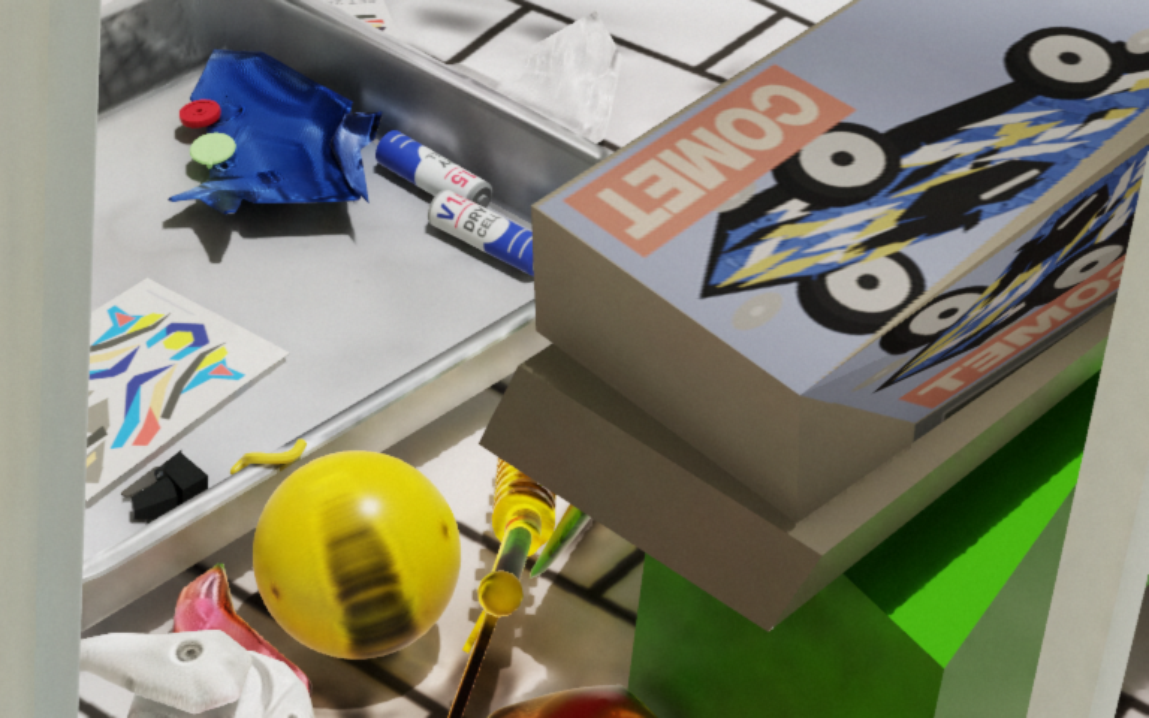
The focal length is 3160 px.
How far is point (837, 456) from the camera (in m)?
0.792
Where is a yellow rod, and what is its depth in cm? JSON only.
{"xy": [534, 515], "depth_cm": 94.6}
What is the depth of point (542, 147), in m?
1.138
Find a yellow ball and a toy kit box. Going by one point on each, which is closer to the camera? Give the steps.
Yellow ball: at (338, 552), depth ≈ 91.5 cm
Toy kit box: at (699, 507), depth ≈ 80.6 cm
Depths: 80.6 < 91.5
Answer: toy kit box
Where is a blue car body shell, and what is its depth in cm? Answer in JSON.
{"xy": [264, 106], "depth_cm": 117.1}
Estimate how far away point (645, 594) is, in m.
0.929
